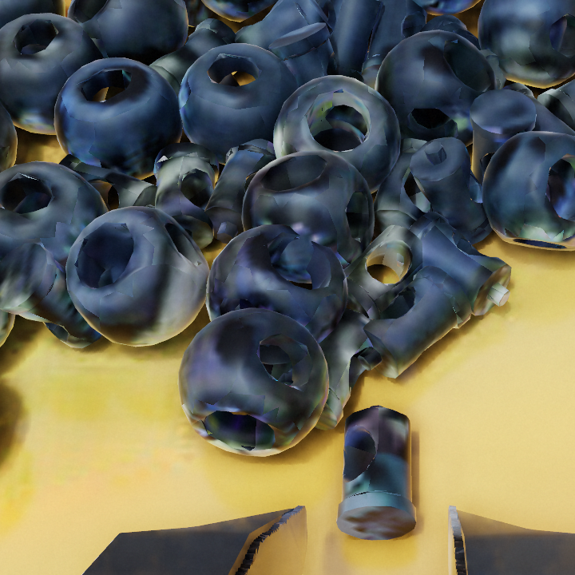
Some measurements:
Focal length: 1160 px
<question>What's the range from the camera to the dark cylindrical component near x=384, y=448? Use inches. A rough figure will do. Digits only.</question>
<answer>5</answer>
